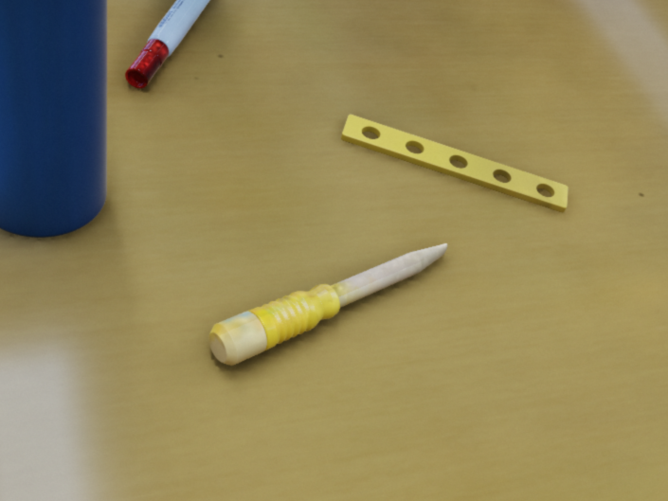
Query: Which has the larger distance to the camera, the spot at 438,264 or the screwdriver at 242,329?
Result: spot at 438,264
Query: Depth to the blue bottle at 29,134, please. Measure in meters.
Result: 0.428
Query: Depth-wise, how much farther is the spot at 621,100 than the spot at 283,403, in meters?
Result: 0.234
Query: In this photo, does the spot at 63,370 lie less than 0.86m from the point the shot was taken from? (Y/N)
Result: Y
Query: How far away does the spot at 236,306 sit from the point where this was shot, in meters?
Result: 0.478
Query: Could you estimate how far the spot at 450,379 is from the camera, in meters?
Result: 0.472
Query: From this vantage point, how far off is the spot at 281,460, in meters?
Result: 0.422
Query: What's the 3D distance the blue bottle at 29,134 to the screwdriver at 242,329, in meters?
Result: 0.134
